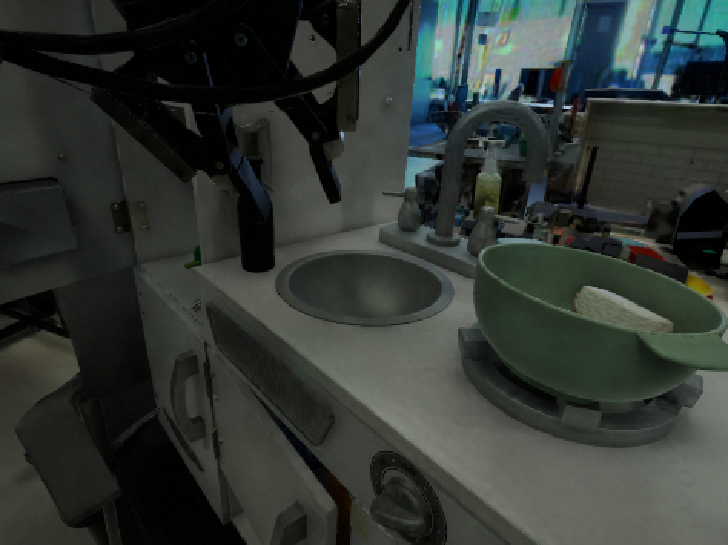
For this image, determine the depth of the spray bottle at (x=483, y=195).
Options: 1444 mm | 6789 mm | 3131 mm
1444 mm
What distance separates the light green bowl at (x=607, y=367) from the camera?
Options: 398 mm | 185 mm | 1847 mm | 857 mm
185 mm
Compute the norm of the vector from the light green bowl at (x=607, y=367) to the spray bottle at (x=483, y=195).
Options: 769 mm | 1330 mm
1330 mm
Which is closest to the camera between the surface at (x=112, y=45) and the surface at (x=241, y=49)?
Options: the surface at (x=241, y=49) | the surface at (x=112, y=45)
the surface at (x=112, y=45)
Which has the lower depth value, the surface at (x=547, y=335) or the surface at (x=76, y=472)?
Options: the surface at (x=76, y=472) | the surface at (x=547, y=335)
the surface at (x=547, y=335)
For this image, determine the depth of the surface at (x=122, y=375).
Options: 684 mm | 2346 mm | 1267 mm | 370 mm
684 mm
quick q: the surface at (x=675, y=295) under 100 mm from the cam?
Options: No | Yes
No
